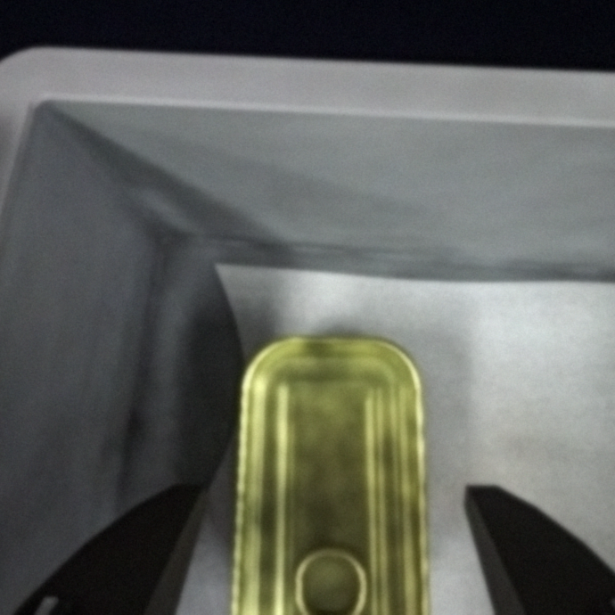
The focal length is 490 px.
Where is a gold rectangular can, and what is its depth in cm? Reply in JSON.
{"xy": [325, 506], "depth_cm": 14.3}
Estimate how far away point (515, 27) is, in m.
0.248
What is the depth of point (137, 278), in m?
0.191
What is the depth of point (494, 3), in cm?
25.1
